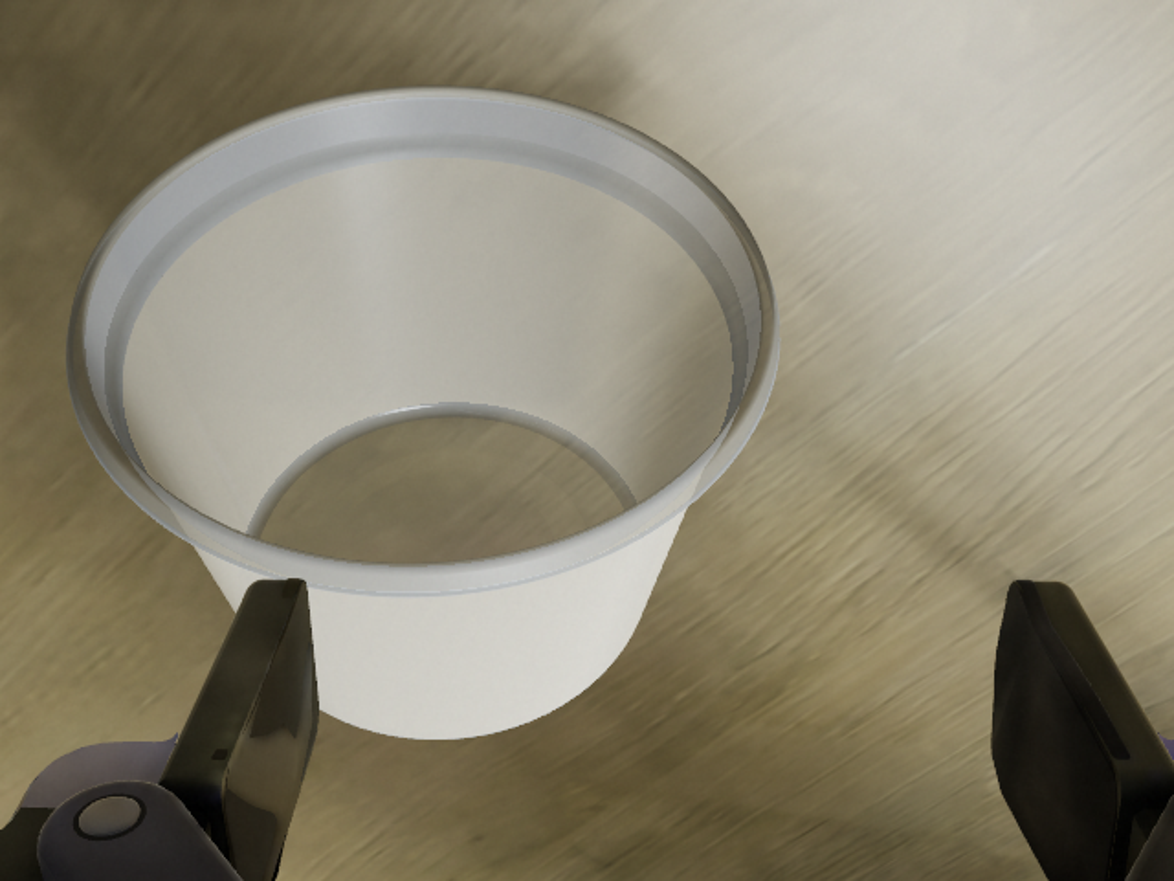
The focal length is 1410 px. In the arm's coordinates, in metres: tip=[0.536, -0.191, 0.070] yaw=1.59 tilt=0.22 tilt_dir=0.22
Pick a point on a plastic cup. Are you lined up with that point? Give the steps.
Plastic cup: pixel (387, 380)
Where the gripper would land: (598, 154)
Gap right in the image ≈ -0.046 m
Gap up in the image ≈ -0.058 m
Image right, in the arm's axes = (cos(yaw), sin(yaw)) = (cos(1.59), sin(1.59)) = (-0.019, 1.000)
Image up, in the arm's axes = (-sin(yaw), cos(yaw)) = (-1.000, -0.019)
Move = gap right * image right + gap up * image up = -0.046 * (-0.019, 1.000) + (-0.058) * (-1.000, -0.019) = (0.059, -0.045) m
New position = tip + move = (0.536, -0.191) + (0.059, -0.045) = (0.595, -0.236) m
Length of the move = sqrt(0.059^2 + (-0.045)^2) = 0.074 m
Lined up (within 0.02 m)? 0.074 >= 0.02, so no
